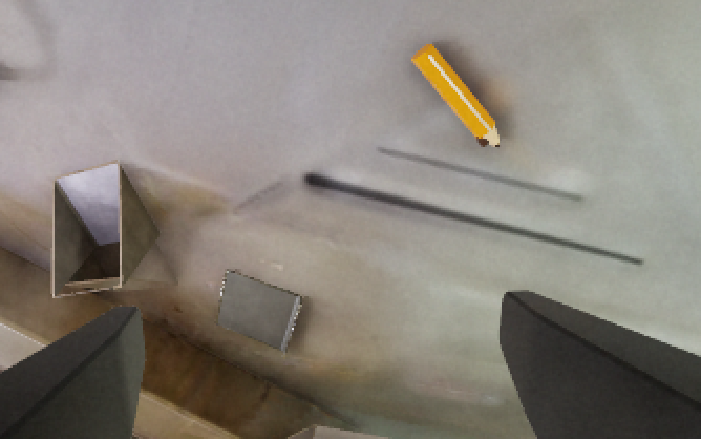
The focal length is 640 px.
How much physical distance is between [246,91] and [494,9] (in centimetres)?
10.8

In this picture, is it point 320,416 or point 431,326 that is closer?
point 431,326

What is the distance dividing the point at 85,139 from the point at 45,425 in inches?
10.73

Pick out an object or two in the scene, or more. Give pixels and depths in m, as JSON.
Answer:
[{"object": "orange pencil", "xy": [431, 55], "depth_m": 0.250}, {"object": "short metal stud offcut", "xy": [93, 194], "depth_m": 0.332}]

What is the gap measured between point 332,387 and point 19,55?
9.82 inches

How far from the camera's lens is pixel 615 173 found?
0.273 metres

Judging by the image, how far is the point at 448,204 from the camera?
0.296 metres

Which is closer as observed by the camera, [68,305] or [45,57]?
[45,57]

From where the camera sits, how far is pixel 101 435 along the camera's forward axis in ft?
0.280

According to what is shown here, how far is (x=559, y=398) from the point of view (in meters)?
0.095

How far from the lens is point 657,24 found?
0.237 meters

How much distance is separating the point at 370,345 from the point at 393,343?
0.52 inches

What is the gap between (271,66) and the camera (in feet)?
0.894

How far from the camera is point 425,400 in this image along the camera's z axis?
0.375 metres

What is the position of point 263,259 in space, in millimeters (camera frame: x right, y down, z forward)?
(-47, 21, 337)

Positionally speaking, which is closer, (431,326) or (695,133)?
(695,133)

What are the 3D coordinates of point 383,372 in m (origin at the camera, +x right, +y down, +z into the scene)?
(0.017, 0.087, 0.369)

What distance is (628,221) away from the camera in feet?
0.934
